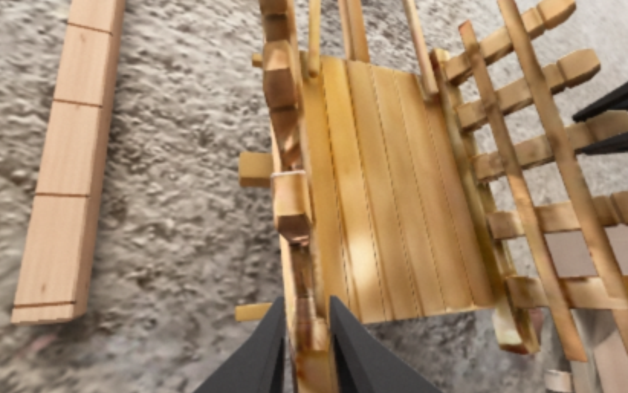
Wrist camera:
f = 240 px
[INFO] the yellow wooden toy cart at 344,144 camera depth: 0.227 metres
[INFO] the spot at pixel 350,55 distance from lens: 0.290 metres
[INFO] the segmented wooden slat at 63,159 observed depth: 0.175 metres
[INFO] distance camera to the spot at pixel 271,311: 0.084 metres
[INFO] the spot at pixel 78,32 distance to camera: 0.207 metres
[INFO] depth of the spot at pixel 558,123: 0.221 metres
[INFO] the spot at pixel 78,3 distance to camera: 0.214 metres
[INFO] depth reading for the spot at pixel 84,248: 0.169 metres
